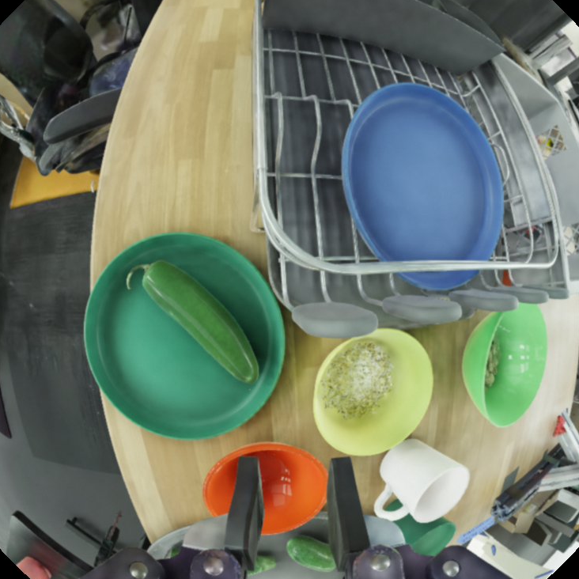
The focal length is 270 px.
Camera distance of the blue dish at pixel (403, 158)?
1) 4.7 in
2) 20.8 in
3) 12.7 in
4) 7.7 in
4

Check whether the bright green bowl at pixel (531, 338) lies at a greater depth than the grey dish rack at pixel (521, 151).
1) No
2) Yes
2

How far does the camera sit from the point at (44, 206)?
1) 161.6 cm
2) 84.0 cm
2

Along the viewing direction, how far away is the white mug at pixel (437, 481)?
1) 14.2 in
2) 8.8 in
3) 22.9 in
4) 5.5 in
2

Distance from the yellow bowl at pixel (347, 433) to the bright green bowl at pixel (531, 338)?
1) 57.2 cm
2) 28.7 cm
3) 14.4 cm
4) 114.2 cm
2

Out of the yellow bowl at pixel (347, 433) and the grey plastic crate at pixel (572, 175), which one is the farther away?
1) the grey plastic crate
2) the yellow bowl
1

